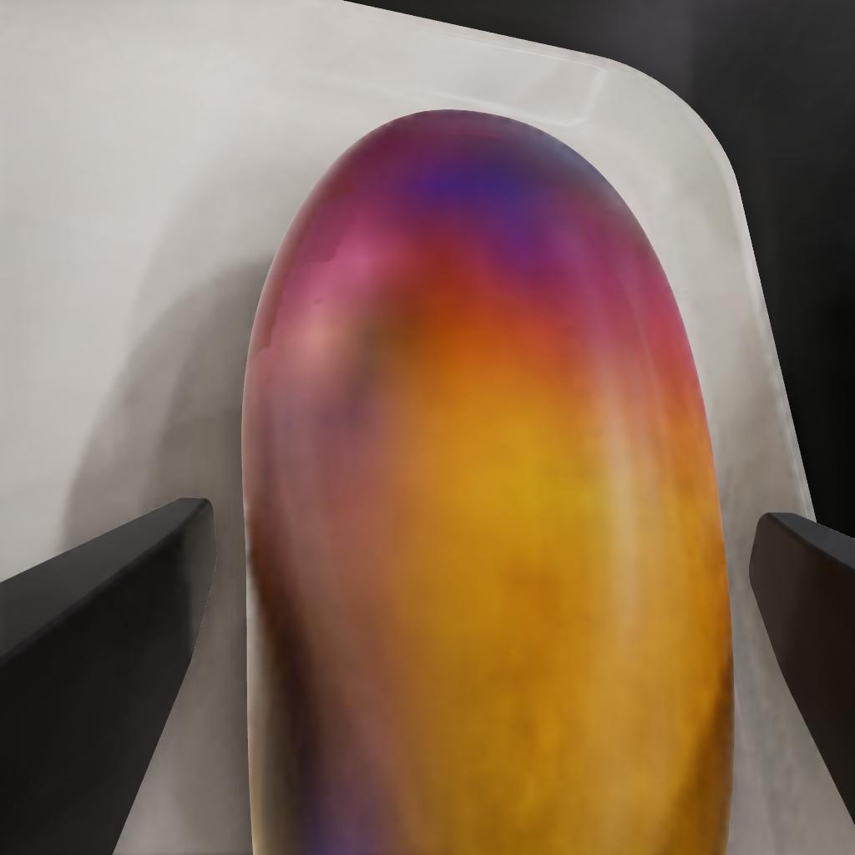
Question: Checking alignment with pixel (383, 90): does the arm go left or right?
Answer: left

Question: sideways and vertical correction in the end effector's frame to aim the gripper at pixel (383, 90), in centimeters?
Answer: 2 to the left, 6 up

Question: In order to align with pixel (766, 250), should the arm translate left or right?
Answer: right

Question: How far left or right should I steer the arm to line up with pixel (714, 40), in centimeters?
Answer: 7 to the right

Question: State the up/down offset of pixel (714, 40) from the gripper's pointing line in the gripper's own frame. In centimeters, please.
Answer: 7 up

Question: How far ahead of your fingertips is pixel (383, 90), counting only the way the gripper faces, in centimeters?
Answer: 9

